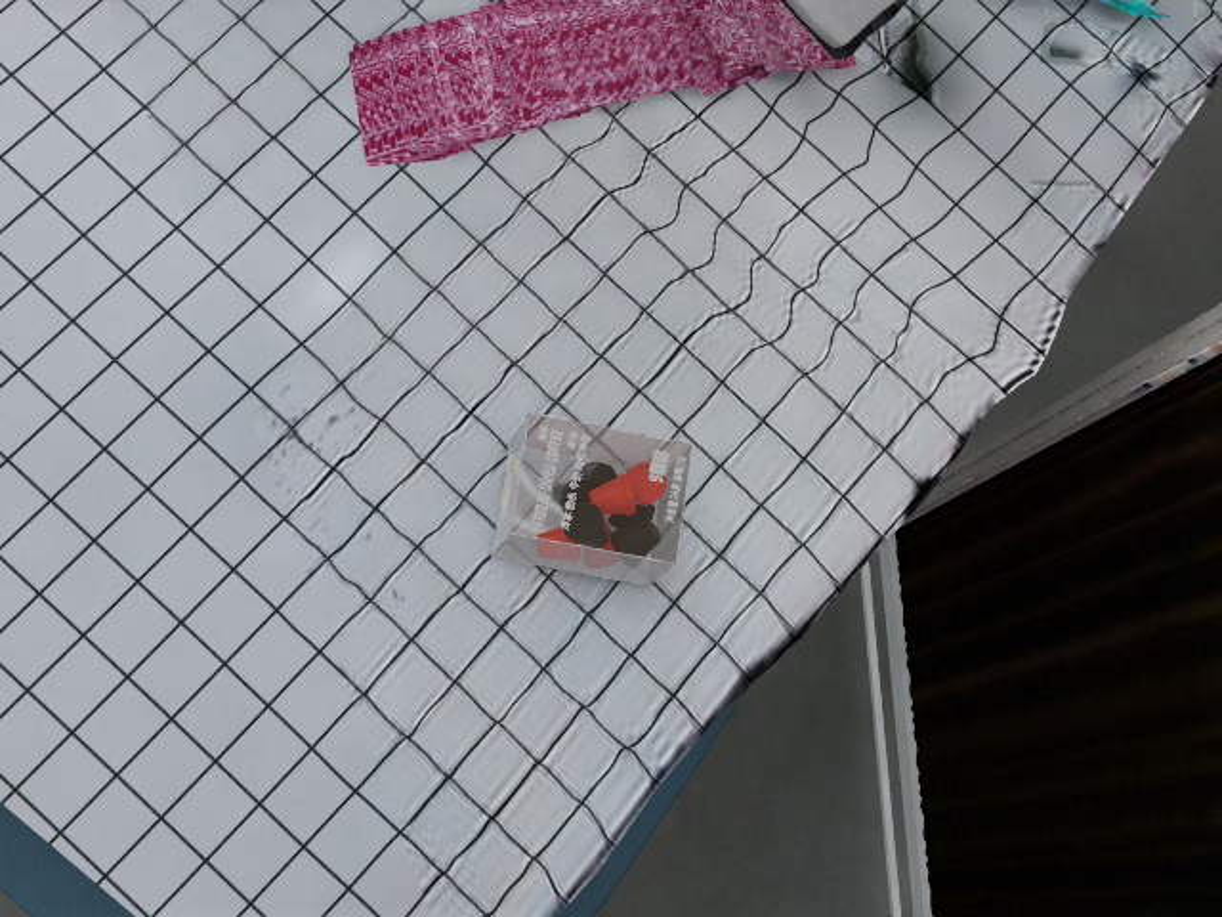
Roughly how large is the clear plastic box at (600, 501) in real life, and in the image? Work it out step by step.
Actual span: about 12.3 cm
Opposite edges: (502, 483), (683, 516)
Span in pixels = sqrt((683 - 502)^2 + (516 - 483)^2) = 184 px
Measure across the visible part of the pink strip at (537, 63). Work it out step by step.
Actual span: about 26.4 cm
Opposite edges: (357, 108), (700, 23)
Span in pixels = sqrt((700 - 357)^2 + (108 - 23)^2) = 353 px
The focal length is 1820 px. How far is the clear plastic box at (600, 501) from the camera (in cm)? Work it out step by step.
Depth = focal length * actual span / span in pixels = 1820 * 12.3 / 184 = 121.7 cm
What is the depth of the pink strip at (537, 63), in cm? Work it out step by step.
Depth = focal length * actual span / span in pixels = 1820 * 26.4 / 353 = 136.1 cm
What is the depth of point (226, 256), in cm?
123.8
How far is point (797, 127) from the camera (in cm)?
135.3
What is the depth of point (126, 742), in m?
1.151
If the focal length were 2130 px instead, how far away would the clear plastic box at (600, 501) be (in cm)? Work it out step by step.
Depth = focal length * actual span / span in pixels = 2130 * 12.3 / 184 = 142.4 cm
